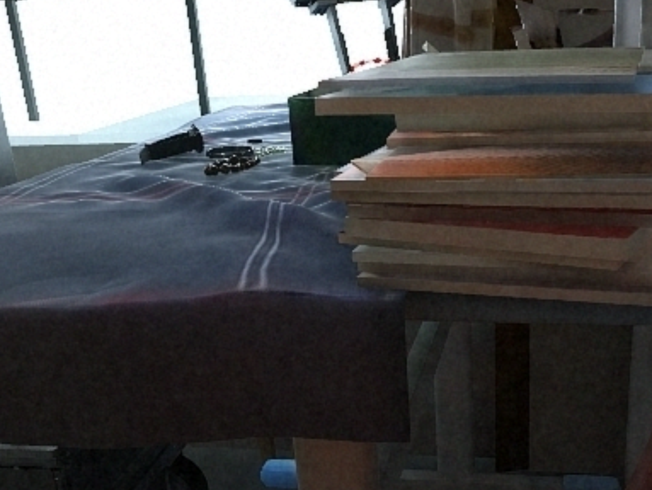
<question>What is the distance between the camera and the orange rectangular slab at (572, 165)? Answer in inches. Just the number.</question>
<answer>18.9</answer>
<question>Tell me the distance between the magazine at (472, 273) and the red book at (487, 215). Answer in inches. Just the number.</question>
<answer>1.5</answer>
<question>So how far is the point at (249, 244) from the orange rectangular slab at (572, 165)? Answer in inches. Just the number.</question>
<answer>9.9</answer>
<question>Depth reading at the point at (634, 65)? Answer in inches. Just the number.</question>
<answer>20.0</answer>
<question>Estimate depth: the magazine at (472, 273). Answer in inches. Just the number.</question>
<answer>19.7</answer>
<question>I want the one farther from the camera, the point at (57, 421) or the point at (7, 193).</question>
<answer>point at (7, 193)</answer>
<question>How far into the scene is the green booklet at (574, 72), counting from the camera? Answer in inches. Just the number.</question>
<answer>18.9</answer>
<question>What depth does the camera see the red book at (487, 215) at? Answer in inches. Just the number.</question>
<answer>19.3</answer>
